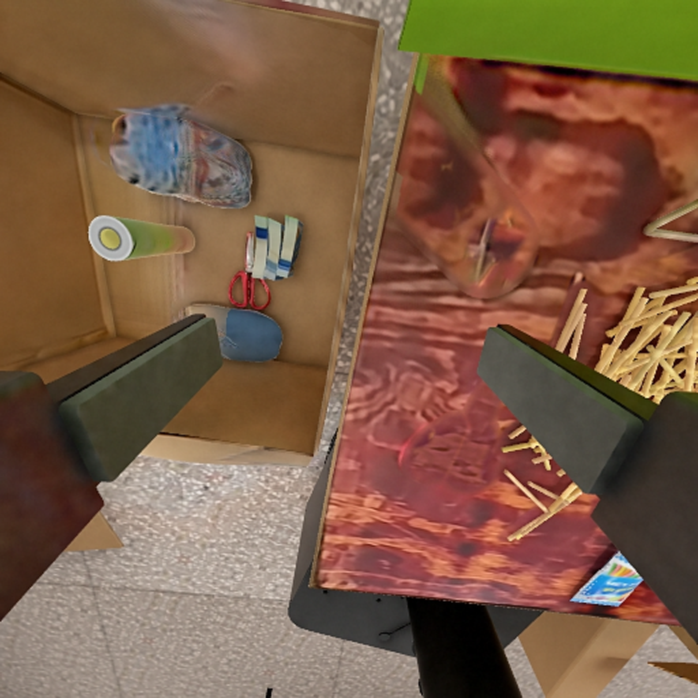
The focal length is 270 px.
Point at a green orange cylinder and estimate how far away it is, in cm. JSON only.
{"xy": [105, 241], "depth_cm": 37.2}
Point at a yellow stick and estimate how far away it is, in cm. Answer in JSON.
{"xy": [652, 326], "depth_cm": 20.2}
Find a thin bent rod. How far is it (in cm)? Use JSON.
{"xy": [683, 236], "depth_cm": 18.7}
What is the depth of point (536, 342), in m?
0.073
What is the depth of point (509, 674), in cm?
43.1
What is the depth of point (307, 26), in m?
0.228
